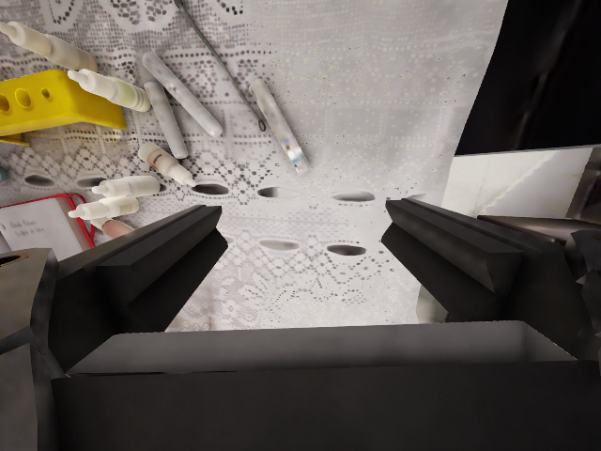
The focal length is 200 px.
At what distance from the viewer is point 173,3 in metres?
0.20

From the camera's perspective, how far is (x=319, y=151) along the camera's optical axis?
0.22m

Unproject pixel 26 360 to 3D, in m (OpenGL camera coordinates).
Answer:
(-0.023, -0.011, -0.016)

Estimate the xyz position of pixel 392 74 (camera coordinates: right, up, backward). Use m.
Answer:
(0.088, 0.145, -0.189)

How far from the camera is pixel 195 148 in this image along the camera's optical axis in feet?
0.77

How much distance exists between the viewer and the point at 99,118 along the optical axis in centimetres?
21.1

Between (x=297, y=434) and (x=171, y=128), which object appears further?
(x=171, y=128)

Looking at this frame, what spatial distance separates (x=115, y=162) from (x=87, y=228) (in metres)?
0.12

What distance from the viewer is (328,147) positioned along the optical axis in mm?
215

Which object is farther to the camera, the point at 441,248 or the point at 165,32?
the point at 165,32

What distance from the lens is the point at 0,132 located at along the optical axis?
213 millimetres

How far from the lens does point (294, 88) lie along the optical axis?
204 mm

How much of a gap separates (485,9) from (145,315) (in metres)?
0.30

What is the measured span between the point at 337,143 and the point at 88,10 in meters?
0.30

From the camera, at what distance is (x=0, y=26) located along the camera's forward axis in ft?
0.53

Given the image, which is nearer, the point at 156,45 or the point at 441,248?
the point at 441,248

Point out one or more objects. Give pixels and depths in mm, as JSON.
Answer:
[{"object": "yellow green dropper bottle", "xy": [137, 100], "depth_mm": 210}, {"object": "white dropper bottle", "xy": [70, 54], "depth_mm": 198}]

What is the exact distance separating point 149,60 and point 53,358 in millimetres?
273
